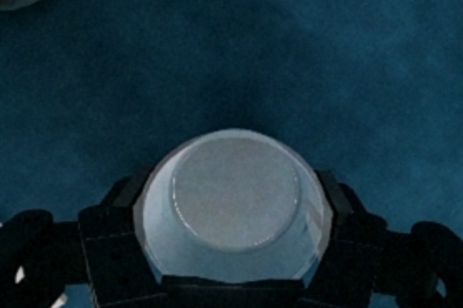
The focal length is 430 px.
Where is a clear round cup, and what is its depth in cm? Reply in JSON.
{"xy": [212, 205], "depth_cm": 17.5}
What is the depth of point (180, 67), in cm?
17.7
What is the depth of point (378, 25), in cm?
17.1
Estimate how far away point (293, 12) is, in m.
0.171
